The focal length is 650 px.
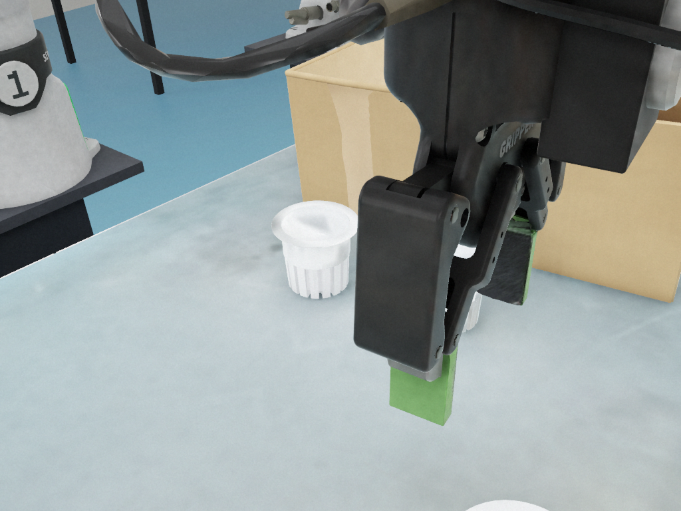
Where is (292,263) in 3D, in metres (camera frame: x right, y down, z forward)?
(-0.036, 0.006, 0.493)

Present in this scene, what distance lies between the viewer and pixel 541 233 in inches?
19.99

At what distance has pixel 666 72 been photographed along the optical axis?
6.87 inches

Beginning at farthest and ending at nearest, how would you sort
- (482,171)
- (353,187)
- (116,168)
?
(116,168), (353,187), (482,171)

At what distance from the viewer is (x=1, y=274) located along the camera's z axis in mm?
682

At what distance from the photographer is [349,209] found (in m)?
0.508

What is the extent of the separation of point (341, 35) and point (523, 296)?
0.202 m

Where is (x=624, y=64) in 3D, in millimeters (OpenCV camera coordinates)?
(77, -52, 176)

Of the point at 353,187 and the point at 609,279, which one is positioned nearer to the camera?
the point at 609,279

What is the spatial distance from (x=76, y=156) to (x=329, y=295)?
341 millimetres

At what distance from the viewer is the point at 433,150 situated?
207 mm

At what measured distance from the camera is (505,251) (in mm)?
302

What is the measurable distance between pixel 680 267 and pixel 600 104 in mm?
335

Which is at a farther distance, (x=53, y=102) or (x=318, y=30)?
(x=53, y=102)

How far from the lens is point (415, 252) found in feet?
0.609

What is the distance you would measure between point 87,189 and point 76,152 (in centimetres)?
4.3

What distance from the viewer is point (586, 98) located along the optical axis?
0.186 m
